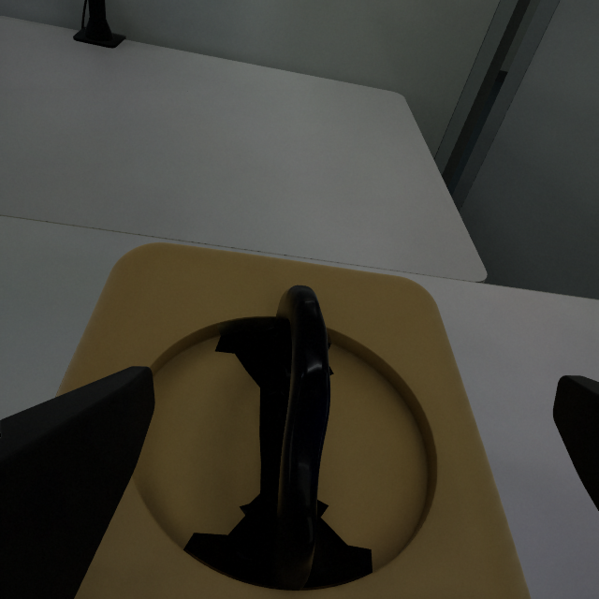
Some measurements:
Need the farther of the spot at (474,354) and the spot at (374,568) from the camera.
the spot at (474,354)

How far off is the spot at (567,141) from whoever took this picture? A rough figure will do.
approx. 40 inches

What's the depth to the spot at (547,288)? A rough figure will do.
approx. 45 inches

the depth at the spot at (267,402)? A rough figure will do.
approx. 8 inches

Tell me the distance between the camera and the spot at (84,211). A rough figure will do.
approx. 21 inches

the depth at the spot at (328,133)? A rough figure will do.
approx. 32 inches

